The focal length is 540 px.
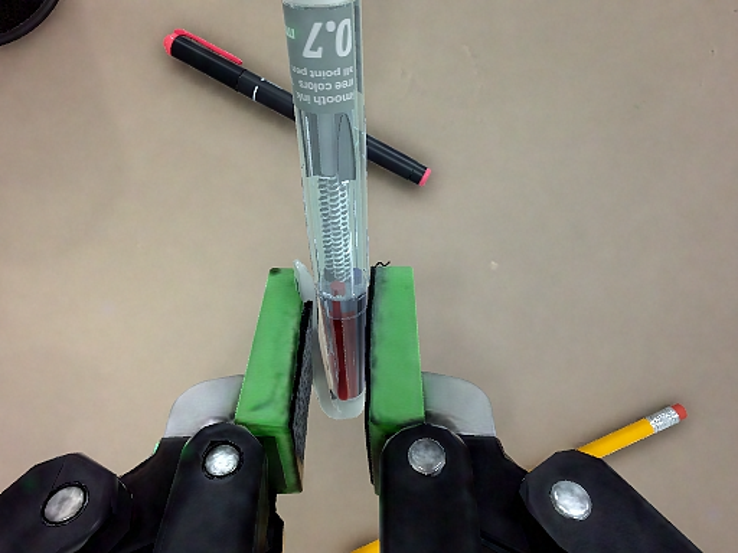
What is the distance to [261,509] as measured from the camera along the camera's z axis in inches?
2.76

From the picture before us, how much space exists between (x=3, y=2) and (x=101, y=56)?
4.0 cm

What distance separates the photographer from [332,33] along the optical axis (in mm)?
70

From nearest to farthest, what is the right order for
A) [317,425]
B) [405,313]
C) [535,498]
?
[535,498], [405,313], [317,425]

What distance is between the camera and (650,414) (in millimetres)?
241

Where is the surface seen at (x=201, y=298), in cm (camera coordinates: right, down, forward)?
(-7.5, 1.0, 24.2)

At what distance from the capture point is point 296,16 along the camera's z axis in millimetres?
69

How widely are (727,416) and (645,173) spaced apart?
11.5 centimetres

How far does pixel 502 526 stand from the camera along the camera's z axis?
0.230 ft

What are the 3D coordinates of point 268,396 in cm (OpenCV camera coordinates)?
(-1.5, 1.8, 8.3)

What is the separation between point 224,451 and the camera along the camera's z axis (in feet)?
0.24

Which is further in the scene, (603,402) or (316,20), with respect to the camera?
(603,402)

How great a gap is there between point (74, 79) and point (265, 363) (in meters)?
0.23

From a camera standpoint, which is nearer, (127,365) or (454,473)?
(454,473)

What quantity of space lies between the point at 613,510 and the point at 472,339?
0.577ft

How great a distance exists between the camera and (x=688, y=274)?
246 millimetres

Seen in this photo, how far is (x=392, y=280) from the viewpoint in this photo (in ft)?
0.34
